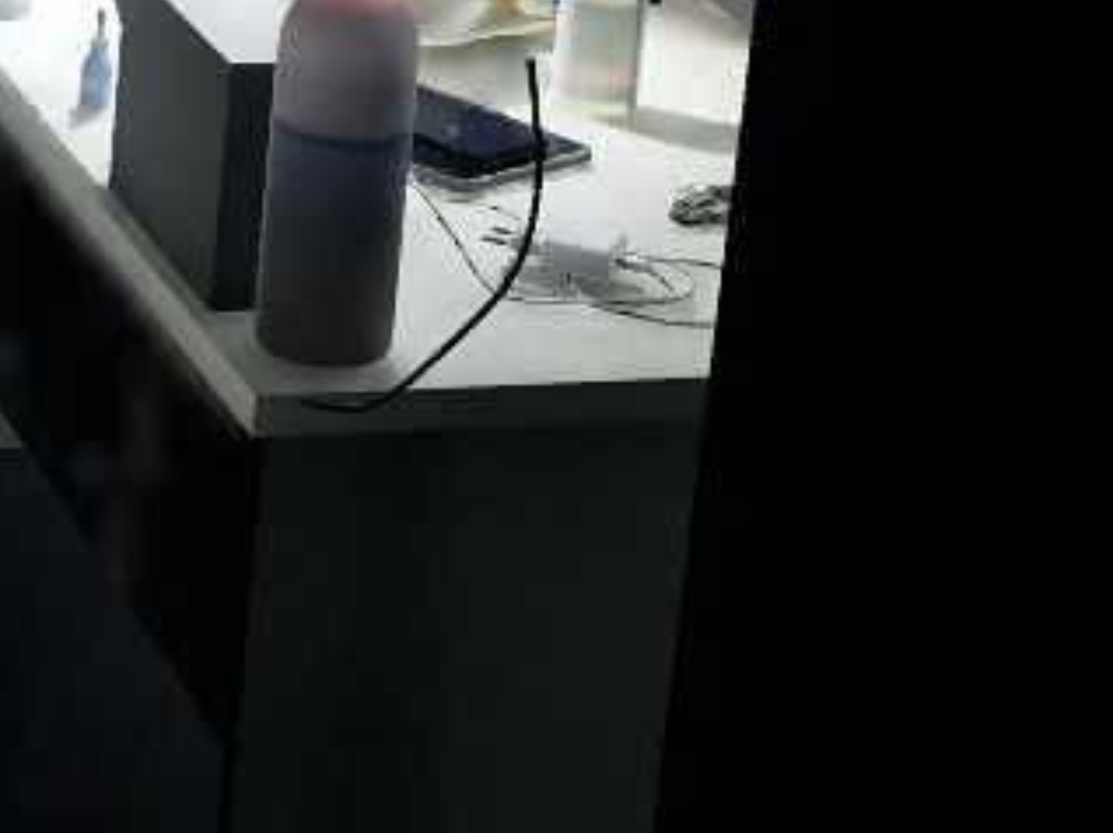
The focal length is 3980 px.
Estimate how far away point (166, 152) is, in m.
2.35
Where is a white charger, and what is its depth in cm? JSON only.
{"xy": [603, 264], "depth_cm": 234.8}
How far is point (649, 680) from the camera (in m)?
2.32
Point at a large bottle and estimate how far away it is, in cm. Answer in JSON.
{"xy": [358, 61], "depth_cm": 214.5}
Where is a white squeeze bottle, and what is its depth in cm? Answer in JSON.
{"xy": [610, 82], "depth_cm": 266.4}
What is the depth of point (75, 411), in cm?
282.7
